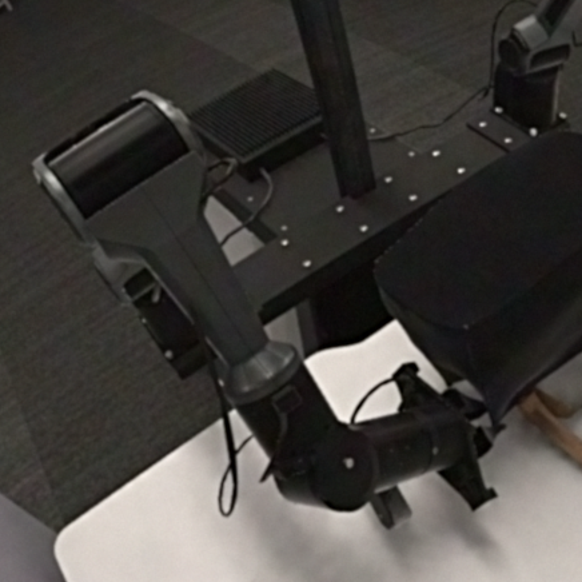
1. distance from camera to the spot at pixel (234, 302)?
~15.4 inches
2. I want to know how far the black bag at (579, 251) is from the camera.
~18.3 inches
3. I want the depth gap: how far behind the spot at pixel (387, 503) is the spot at pixel (70, 542)?
~4.1 inches
